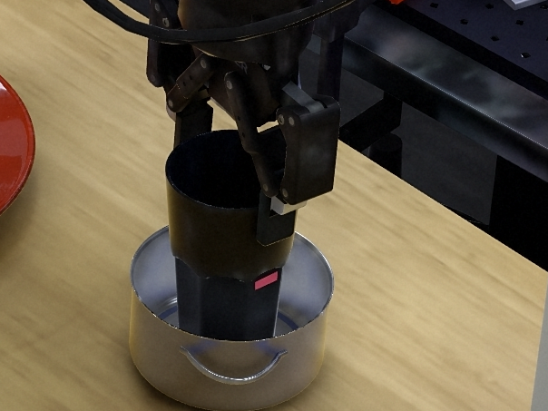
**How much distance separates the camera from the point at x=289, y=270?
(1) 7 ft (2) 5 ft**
(1) 7 ft

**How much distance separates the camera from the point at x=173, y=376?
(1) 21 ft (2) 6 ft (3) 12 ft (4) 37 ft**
(2) 6 ft

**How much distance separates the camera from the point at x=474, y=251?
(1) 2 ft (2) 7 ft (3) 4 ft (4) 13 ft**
(2) 7 ft

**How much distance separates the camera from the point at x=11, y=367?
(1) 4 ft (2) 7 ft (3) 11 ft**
(2) 7 ft

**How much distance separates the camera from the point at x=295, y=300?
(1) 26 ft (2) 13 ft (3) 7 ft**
(3) 7 ft

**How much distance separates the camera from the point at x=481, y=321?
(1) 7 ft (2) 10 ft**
(1) 7 ft

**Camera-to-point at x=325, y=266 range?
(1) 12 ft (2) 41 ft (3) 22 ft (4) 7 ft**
(4) 7 ft

